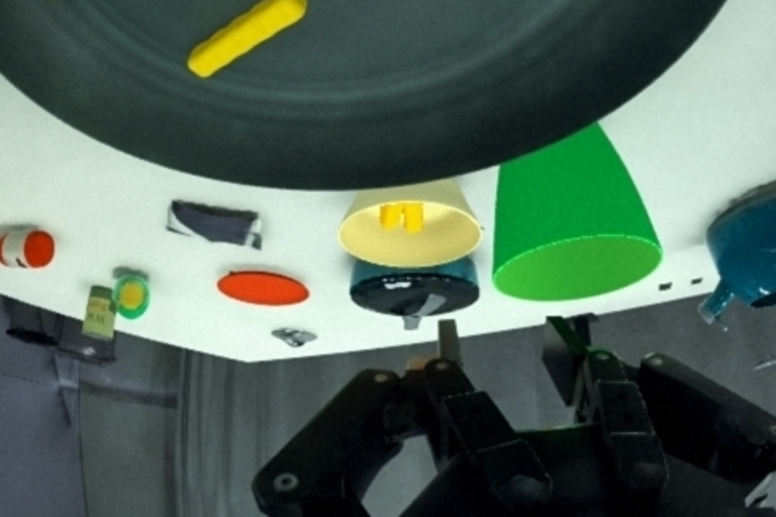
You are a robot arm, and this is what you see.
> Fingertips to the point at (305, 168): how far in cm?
11.5
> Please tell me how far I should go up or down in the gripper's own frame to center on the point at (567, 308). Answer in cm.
11.1 down
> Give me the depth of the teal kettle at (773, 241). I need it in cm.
21.0
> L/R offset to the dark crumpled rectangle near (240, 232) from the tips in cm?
16.8 left
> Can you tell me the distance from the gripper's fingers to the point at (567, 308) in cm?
37.1
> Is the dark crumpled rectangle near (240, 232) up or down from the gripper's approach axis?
up
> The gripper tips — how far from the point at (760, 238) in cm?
23.1
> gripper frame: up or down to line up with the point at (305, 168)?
up
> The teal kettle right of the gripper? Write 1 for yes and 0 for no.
1
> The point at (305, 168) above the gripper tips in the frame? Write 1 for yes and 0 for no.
1
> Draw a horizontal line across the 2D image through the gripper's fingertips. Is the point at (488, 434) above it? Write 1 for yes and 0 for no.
0
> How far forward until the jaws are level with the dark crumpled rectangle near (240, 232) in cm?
12.4
